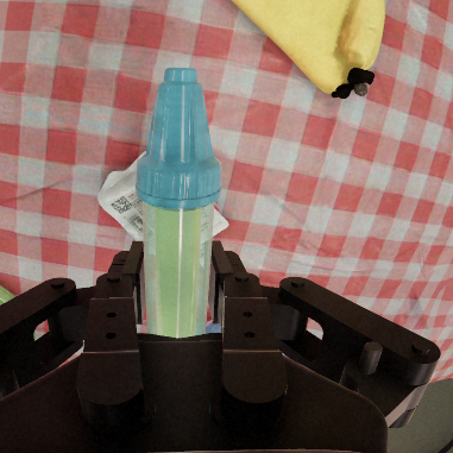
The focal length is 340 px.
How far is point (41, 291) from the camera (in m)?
0.10
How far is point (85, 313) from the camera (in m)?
0.10
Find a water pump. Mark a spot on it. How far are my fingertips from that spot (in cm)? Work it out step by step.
Where the fingertips would meet: at (176, 266), depth ≈ 14.9 cm
Water pump: at (181, 228), depth ≈ 11.4 cm
Forward = object depth - fingertip depth = 11.4 - 14.9 = -3.5 cm
Right of the fingertips ≈ 0.2 cm
Down from the fingertips ≈ -2.2 cm
Distance = sqrt(forward^2 + right^2 + down^2) = sqrt((-3.5)^2 + 0.2^2 + (-2.2)^2) = 4.1 cm
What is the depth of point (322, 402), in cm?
5.4
